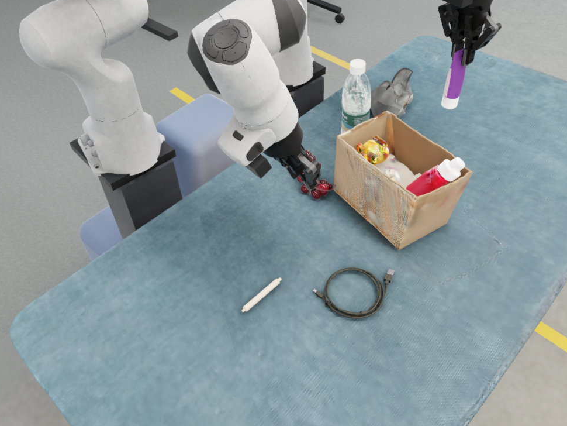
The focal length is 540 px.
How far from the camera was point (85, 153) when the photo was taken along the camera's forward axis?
1.267 metres

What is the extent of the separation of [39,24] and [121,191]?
0.402 metres

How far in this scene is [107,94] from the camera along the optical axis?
3.547 ft

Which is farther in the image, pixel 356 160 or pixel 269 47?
pixel 356 160

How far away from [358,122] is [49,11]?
2.120ft

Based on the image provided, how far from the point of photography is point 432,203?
0.978m

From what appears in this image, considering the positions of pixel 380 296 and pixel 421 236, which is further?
pixel 421 236

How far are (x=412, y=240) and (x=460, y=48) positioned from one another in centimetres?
38.3

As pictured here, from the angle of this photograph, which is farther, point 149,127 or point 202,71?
point 149,127

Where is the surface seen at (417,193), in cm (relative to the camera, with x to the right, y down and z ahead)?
(25.0, -3.7, 101.0)

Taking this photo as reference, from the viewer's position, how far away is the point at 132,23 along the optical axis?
1.039m

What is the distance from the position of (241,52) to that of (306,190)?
509 mm

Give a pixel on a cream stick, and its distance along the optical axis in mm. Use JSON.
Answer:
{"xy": [251, 303], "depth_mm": 974}

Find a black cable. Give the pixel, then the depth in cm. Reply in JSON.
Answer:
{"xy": [388, 277], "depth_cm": 100.3}

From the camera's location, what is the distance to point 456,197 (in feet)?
3.354

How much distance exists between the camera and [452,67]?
1.044 m

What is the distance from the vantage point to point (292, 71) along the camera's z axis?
141.5cm

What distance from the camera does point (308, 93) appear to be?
148.3 centimetres

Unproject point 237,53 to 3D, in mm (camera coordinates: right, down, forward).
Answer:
(-59, -204, 691)
